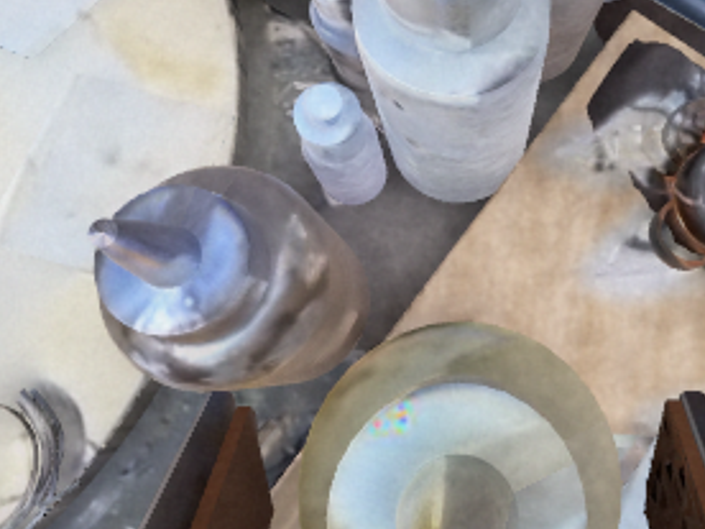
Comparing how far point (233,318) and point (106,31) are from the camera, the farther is point (106,31).
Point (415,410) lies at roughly 80 millimetres from the camera.
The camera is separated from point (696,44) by 216 millimetres.
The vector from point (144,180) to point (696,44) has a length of 189 millimetres.
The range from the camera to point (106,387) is 230 millimetres.
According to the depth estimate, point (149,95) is 243 millimetres from the camera.
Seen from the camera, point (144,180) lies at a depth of 238 millimetres.
